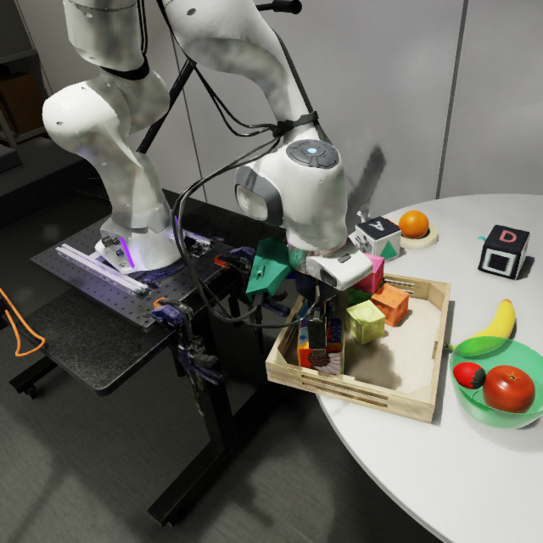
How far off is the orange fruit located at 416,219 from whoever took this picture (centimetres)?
Roughly 106 cm.
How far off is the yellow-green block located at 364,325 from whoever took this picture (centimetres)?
Looks like 81 cm.
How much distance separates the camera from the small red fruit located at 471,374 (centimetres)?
Looks like 68 cm.
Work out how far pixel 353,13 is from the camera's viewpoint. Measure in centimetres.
It's roughly 140 cm from the lens.
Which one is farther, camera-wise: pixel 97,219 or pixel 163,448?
I'd go with pixel 163,448.
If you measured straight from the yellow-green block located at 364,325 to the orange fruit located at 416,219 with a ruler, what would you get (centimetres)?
Around 37 cm, point to point.
